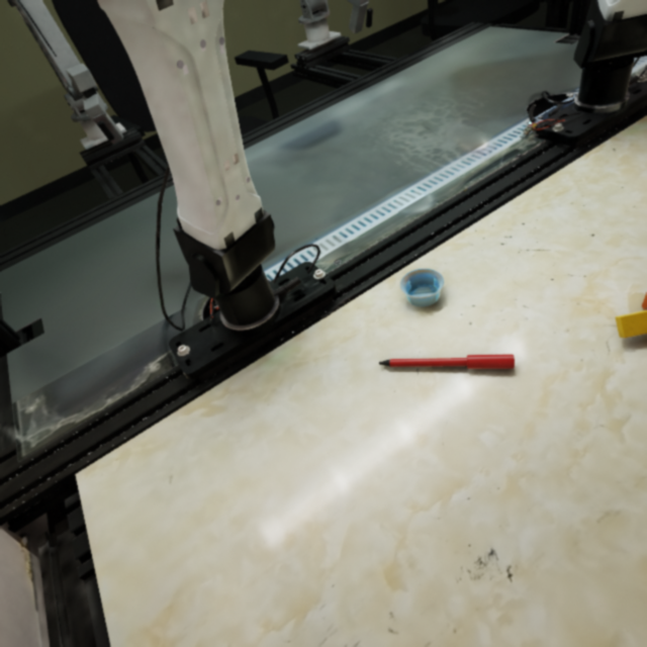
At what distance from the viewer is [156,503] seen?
0.413m

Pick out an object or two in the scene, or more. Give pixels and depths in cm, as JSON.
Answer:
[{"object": "small blue container", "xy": [416, 284], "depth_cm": 53.0}]

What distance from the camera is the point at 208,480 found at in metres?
0.417

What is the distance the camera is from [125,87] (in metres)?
1.627

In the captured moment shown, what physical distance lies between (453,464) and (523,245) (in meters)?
0.297

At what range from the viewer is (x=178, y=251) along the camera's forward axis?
0.702 metres

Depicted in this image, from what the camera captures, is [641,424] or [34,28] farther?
[34,28]

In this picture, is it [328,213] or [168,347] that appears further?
[328,213]

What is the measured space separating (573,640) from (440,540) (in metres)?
0.096

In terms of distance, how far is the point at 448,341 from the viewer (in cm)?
46.5

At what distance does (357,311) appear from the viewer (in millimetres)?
525

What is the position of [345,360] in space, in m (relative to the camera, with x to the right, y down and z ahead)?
(0.023, 0.039, 0.479)

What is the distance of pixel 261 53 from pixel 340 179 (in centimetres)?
123.7

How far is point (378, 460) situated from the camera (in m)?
0.393

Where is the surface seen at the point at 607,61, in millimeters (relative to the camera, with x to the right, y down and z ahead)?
(390, -361, 620)

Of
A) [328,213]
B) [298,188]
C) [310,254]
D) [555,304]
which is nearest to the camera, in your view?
[555,304]

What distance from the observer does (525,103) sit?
77.4 centimetres

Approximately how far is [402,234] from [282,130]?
476mm
